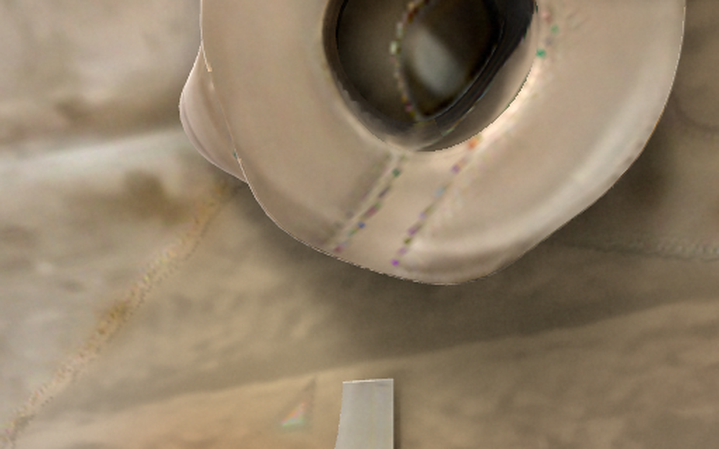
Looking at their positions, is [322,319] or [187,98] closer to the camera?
[187,98]

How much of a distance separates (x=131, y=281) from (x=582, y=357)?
0.253 feet

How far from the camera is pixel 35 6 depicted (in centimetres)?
9.1

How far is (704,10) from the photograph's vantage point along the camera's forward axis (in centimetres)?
9.1

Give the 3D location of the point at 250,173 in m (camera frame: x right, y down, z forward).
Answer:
(-0.014, -0.006, 0.081)

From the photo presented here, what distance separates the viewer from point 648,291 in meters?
0.106

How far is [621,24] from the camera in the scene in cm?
7.4

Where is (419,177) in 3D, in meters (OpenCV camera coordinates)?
(0.008, -0.006, 0.081)

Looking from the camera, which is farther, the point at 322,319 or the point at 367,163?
the point at 322,319

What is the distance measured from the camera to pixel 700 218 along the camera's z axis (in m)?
0.102

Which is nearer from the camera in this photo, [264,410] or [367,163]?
[367,163]

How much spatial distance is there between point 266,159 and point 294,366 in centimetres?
4.5

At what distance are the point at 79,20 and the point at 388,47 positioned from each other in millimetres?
44

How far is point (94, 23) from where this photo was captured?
0.092 meters

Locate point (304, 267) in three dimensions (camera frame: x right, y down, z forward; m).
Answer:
(-0.009, 0.007, 0.105)

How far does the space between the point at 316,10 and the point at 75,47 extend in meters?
0.041

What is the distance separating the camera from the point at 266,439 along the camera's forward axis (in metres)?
0.117

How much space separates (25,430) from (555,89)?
0.107m

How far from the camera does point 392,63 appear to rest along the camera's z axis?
9.1 centimetres

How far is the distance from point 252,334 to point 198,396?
1.6 centimetres

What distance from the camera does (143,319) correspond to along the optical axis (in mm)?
109
